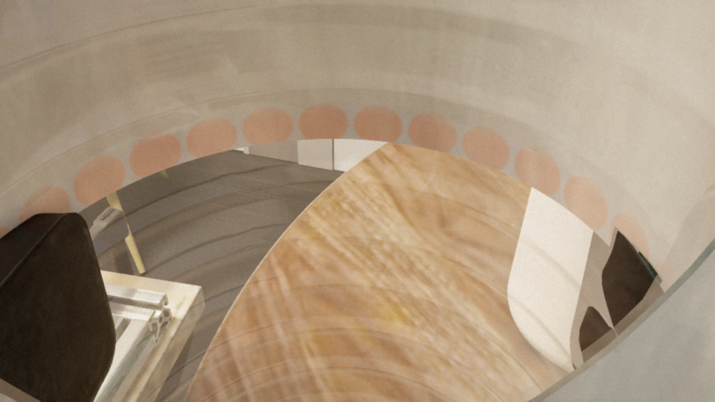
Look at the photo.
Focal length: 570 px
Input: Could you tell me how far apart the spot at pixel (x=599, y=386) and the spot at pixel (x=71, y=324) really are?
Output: 2.3 inches
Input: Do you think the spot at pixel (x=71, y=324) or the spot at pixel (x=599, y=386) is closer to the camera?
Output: the spot at pixel (x=599, y=386)
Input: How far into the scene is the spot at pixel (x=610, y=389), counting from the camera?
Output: 0.7 inches
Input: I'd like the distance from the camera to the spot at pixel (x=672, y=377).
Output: 0.7 inches
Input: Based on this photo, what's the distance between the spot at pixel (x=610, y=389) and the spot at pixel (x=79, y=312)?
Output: 2.4 inches
